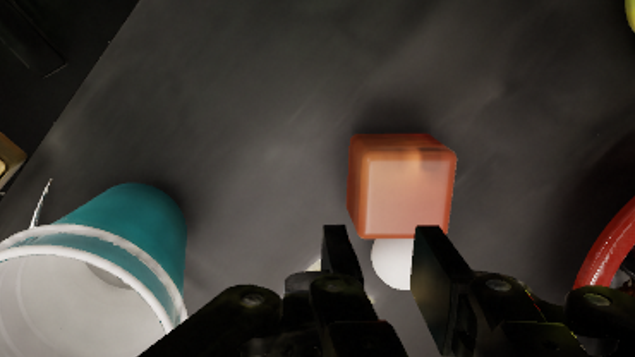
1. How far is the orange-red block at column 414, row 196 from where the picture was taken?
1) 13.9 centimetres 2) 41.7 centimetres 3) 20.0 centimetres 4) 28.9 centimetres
4)
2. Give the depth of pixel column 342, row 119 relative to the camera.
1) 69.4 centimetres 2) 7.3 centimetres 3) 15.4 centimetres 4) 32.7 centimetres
4)
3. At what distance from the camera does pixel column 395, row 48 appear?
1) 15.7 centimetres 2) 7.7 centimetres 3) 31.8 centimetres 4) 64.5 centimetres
3)
